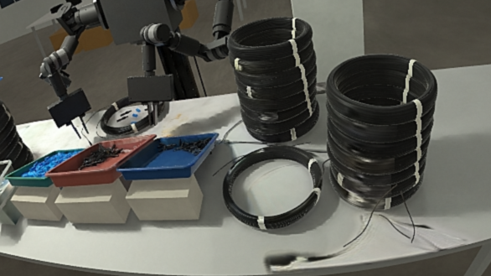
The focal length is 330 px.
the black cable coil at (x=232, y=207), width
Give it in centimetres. That'd be about 26.4 cm.
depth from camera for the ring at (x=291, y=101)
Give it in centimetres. The camera is 93.6 cm from the ring at (x=291, y=101).
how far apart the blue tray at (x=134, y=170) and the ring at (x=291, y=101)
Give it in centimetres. Estimated: 46.9 cm.
